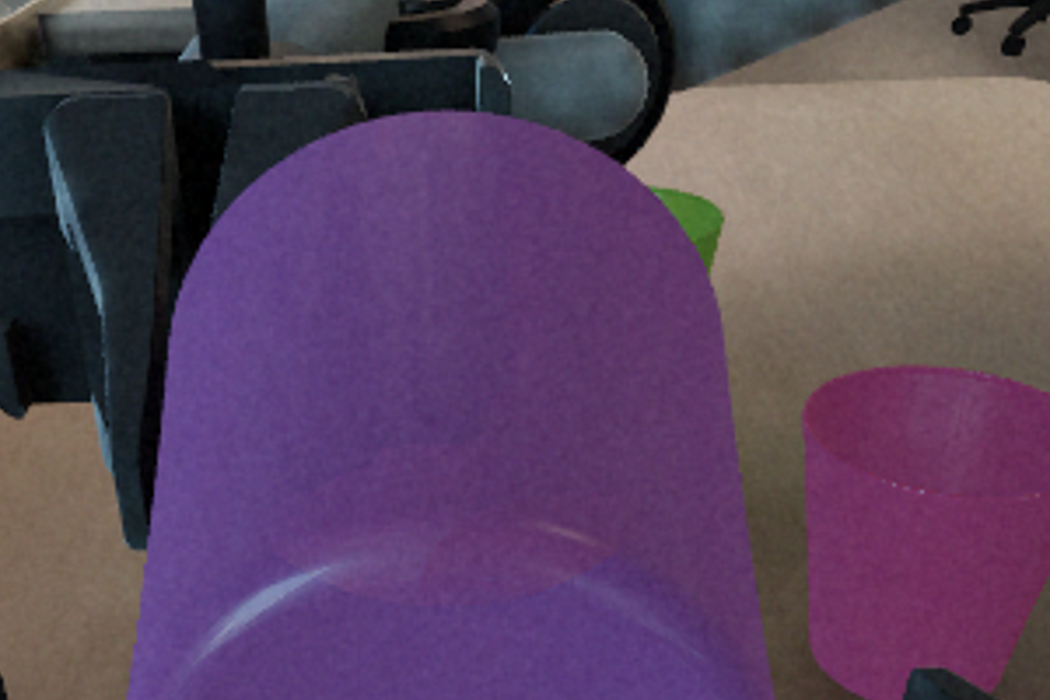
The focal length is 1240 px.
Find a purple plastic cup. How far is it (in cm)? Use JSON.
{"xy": [456, 337], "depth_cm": 11.3}
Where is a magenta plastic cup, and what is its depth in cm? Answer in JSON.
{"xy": [943, 467], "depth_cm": 39.1}
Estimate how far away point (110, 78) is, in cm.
21.9
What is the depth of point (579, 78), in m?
0.313
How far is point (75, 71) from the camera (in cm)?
22.0
